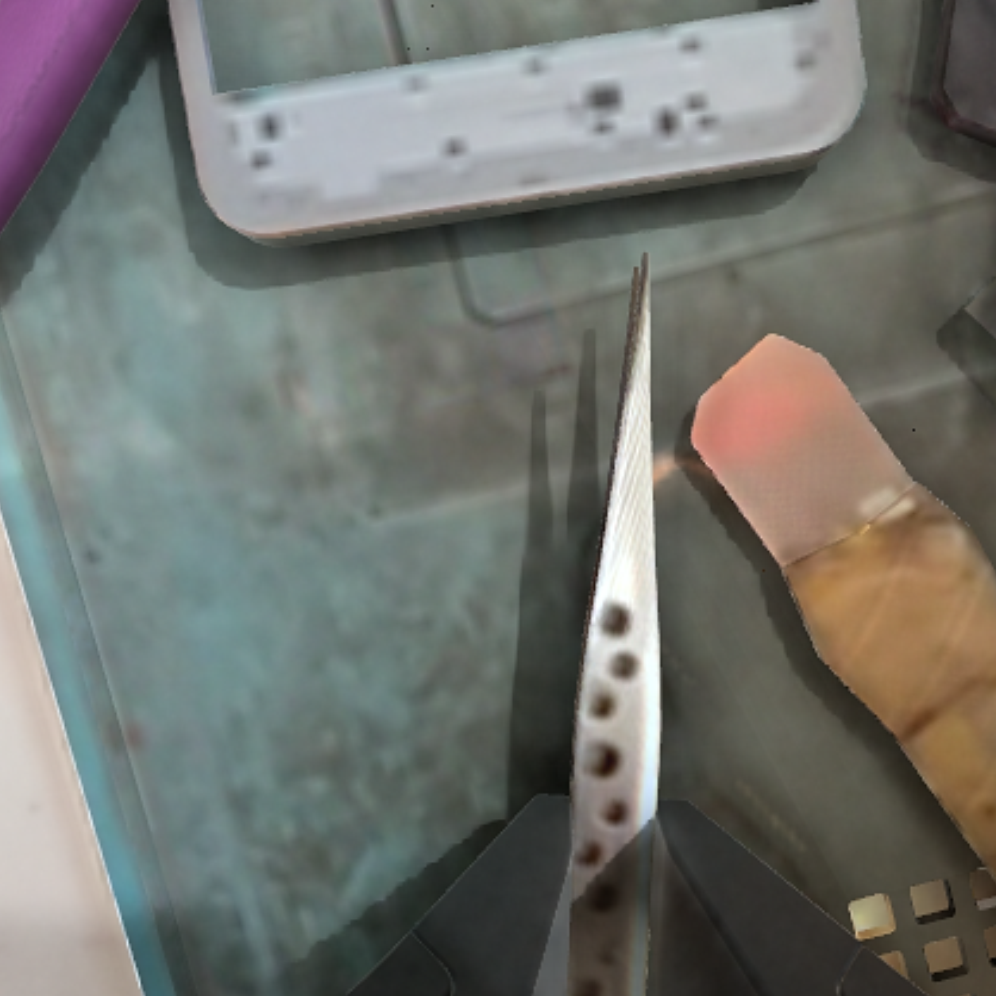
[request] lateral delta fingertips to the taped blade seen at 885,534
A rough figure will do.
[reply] right: 3 centimetres
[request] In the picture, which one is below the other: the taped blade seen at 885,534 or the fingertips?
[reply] the fingertips
